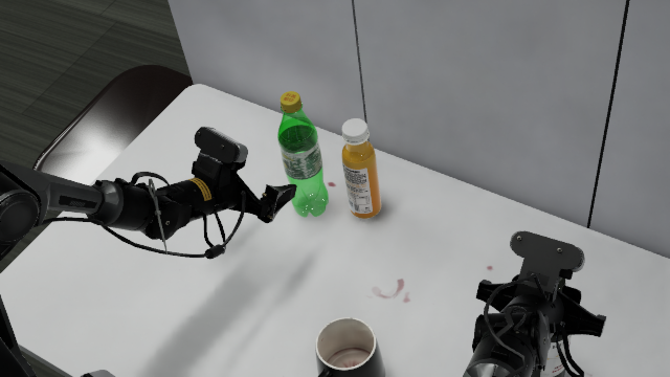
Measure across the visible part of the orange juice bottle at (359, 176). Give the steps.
Actual size ≈ 5.1 cm
Endpoints: (345, 179), (377, 173)
Size in the image = √((377 - 345)² + (179 - 173)²) = 33 px
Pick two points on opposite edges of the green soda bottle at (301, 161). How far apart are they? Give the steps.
Actual size ≈ 6.1 cm
Endpoints: (282, 165), (321, 157)
Size in the image = √((321 - 282)² + (165 - 157)²) = 40 px
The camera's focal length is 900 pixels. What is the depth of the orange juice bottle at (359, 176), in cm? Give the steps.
Distance from the camera = focal length × actual size / size in the image = 900 × 5.1 / 33 = 139.1 cm
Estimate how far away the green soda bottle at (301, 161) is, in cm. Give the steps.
Distance from the camera = focal length × actual size / size in the image = 900 × 6.1 / 40 = 137.2 cm
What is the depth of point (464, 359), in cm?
127.4
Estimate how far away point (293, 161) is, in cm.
137.1
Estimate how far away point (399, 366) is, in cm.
127.9
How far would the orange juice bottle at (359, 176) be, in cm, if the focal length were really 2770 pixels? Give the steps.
Distance from the camera = focal length × actual size / size in the image = 2770 × 5.1 / 33 = 428.1 cm
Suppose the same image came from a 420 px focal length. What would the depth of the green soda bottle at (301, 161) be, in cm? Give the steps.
Distance from the camera = focal length × actual size / size in the image = 420 × 6.1 / 40 = 64.0 cm
